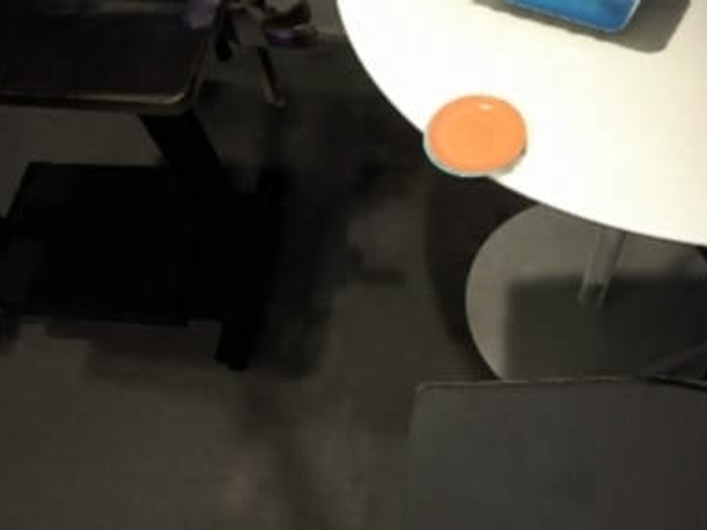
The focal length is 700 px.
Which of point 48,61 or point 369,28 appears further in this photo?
point 48,61

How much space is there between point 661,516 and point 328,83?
5.637ft

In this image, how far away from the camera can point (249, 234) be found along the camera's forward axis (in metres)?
1.72

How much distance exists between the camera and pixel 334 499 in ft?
5.27

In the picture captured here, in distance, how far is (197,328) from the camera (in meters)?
1.87

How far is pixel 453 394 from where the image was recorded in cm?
86.9

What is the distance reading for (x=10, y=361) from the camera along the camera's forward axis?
1.91 m

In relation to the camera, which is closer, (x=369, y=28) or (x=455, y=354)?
(x=369, y=28)

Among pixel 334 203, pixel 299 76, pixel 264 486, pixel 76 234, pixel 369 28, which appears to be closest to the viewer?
pixel 369 28

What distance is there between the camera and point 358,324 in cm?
180.3

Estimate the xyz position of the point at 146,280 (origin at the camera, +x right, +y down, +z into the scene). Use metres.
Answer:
(-0.513, 0.039, 1.720)

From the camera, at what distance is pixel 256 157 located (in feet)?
6.92

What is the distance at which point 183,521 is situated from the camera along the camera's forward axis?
163.5 centimetres

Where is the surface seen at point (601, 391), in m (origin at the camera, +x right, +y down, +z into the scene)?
(0.299, 0.152, 0.844)

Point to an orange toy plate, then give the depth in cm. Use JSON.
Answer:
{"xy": [475, 144], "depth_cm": 69.8}

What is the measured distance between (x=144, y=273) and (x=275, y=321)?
0.36 m

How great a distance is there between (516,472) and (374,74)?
48.4cm

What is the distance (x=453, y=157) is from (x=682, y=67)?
0.830 ft
